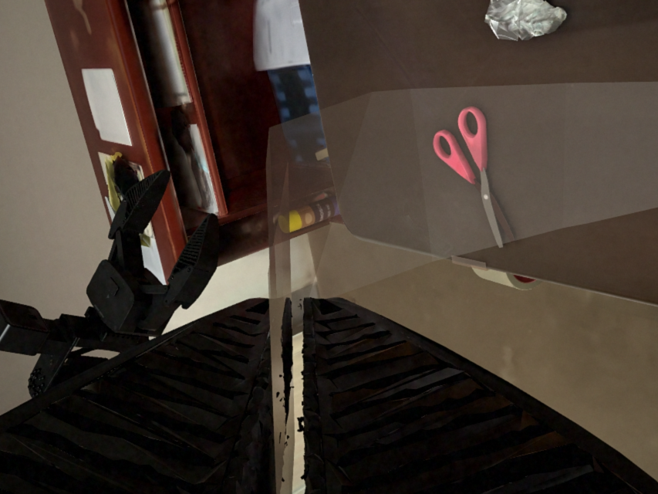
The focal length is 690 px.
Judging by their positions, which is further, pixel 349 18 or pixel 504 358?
pixel 504 358

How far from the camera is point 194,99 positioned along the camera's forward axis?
1636mm

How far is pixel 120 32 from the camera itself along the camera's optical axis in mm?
1445

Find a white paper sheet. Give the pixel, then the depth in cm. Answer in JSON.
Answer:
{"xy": [107, 93], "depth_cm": 159.5}

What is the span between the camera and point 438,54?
2.151 ft

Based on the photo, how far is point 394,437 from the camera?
5.7cm

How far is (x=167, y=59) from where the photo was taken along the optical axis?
165.6 cm

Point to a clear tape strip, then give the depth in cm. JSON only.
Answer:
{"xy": [555, 167], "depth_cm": 21.4}

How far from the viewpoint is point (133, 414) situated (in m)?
0.06

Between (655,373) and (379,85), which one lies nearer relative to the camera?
(379,85)

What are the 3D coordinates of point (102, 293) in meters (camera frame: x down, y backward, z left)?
(0.048, -0.716, 0.233)

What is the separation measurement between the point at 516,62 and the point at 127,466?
1.918 ft

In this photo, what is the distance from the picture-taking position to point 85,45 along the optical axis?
1620 mm

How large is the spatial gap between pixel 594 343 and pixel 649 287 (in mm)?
1141

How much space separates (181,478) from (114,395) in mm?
14

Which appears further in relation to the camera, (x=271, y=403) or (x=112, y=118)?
(x=112, y=118)

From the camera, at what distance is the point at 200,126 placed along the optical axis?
1.66 m

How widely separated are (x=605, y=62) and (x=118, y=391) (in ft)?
1.74

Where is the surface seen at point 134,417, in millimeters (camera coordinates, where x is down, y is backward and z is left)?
(15, -60, 17)
